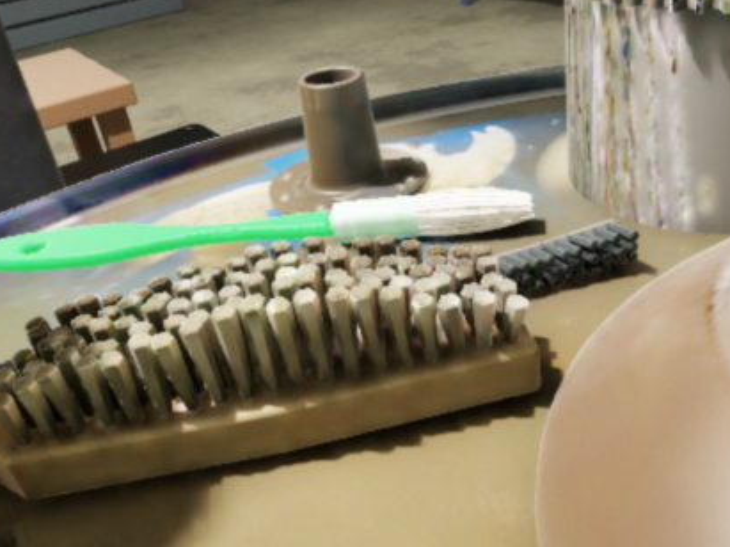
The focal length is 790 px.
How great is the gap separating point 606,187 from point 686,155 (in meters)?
0.028

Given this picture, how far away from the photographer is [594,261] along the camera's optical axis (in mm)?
197

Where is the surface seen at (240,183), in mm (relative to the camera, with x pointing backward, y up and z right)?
(-290, 32, -45)

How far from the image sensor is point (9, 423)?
0.151 meters

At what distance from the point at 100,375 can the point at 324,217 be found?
0.099 m

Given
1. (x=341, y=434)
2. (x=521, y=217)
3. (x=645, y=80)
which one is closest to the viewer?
(x=341, y=434)

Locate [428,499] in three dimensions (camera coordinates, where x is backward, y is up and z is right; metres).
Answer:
(-0.144, -0.042, 0.012)

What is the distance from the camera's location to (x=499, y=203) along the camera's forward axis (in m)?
0.222

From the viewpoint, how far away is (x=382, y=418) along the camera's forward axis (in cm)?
15.9

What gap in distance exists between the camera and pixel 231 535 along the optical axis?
144mm

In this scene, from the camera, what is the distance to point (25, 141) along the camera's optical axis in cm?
52.8

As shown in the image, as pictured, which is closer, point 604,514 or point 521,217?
point 604,514

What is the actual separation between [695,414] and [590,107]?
139mm

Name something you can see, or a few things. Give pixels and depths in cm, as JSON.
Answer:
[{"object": "small gray brush", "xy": [576, 247], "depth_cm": 19.6}, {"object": "wooden handled wire brush", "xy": [176, 377], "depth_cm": 15.1}]

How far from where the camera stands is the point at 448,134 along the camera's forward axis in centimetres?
30.4

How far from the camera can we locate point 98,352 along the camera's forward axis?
6.01 inches

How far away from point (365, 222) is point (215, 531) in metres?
0.109

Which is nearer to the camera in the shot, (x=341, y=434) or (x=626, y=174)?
(x=341, y=434)
